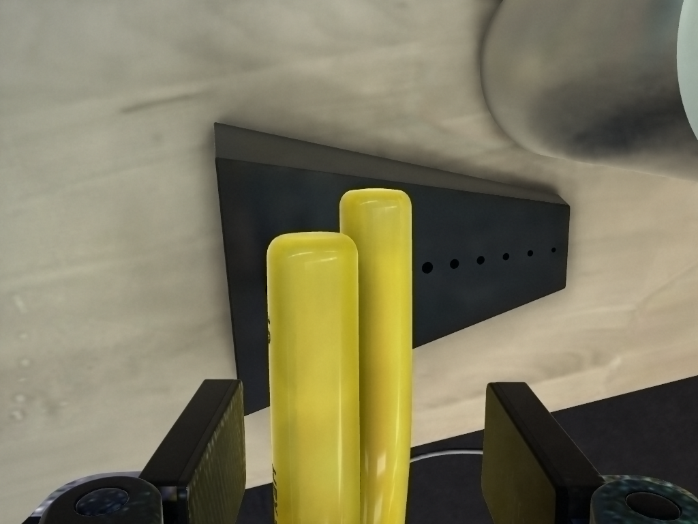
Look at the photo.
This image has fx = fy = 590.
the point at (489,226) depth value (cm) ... 31.7
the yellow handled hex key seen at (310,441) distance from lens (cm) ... 12.0
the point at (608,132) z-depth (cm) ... 22.3
